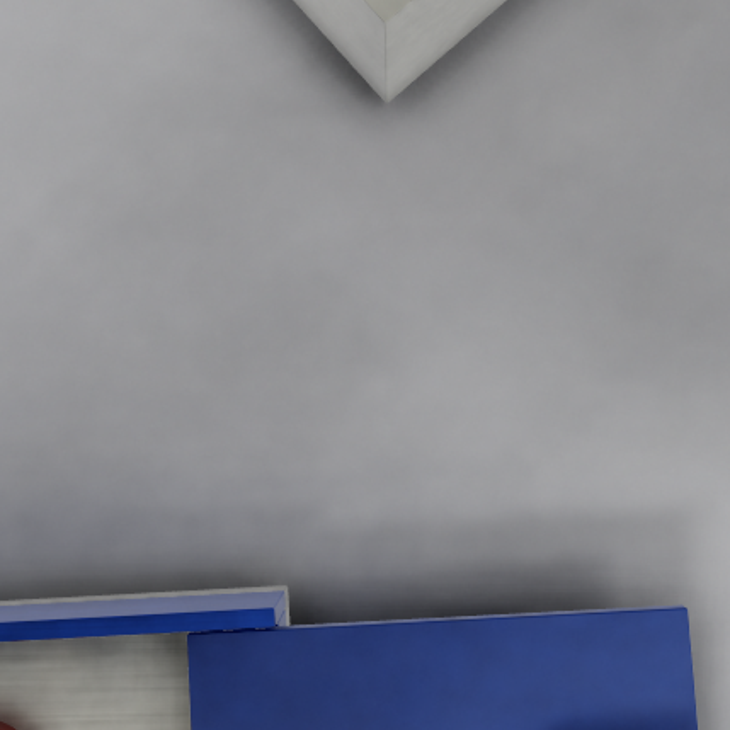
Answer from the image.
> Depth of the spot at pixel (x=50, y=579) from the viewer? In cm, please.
20.9 centimeters.
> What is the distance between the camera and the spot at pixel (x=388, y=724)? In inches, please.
7.3 inches.
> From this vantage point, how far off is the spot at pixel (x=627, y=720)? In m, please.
0.183 meters.
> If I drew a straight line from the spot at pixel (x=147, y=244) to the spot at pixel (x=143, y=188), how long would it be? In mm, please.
10 millimeters.
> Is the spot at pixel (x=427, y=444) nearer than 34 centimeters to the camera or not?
Yes.
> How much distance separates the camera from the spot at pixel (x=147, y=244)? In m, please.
0.211 meters.
